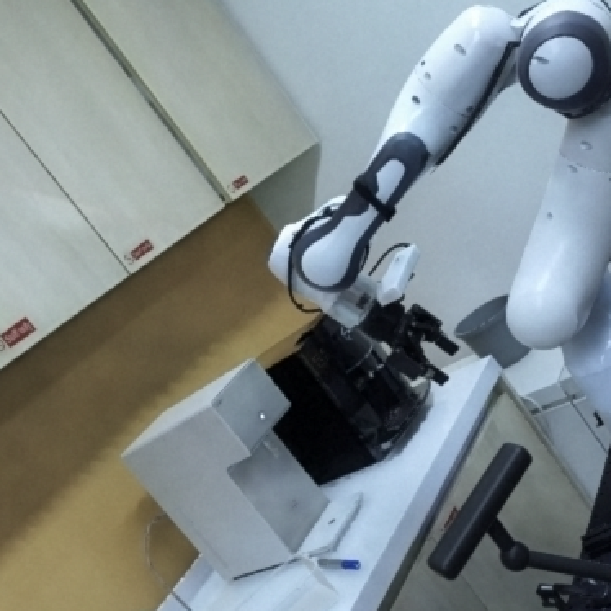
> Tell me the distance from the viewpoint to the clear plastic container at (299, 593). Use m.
1.32 meters
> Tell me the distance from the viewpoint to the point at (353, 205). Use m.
1.12 meters
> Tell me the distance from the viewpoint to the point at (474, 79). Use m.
1.05 meters
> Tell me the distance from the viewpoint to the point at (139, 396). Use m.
1.97 meters
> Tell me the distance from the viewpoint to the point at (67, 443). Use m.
1.77 meters
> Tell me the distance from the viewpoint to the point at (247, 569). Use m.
1.67 meters
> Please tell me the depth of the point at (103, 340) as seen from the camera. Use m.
1.96 meters
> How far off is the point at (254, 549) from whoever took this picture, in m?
1.63 meters
